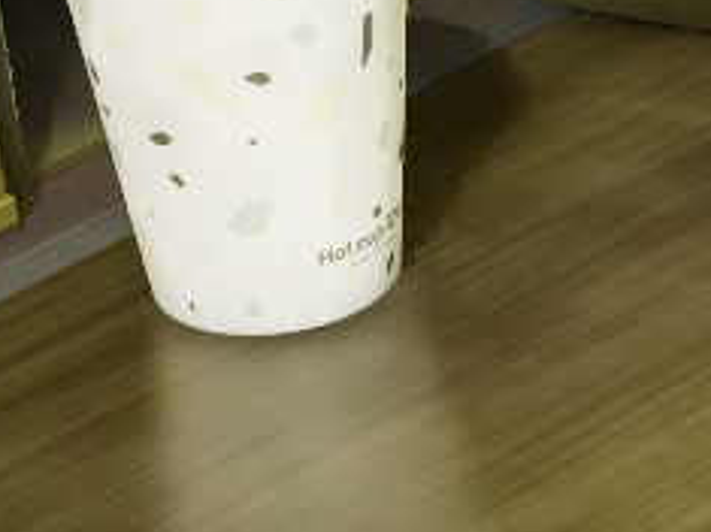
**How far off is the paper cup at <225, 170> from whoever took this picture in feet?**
3.9 feet

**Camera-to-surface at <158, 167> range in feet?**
3.9 feet

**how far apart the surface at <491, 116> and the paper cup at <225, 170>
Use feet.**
0.4 feet

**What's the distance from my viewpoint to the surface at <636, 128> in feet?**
4.2 feet

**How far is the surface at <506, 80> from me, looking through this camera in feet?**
4.3 feet

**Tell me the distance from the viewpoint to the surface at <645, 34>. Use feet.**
4.4 feet

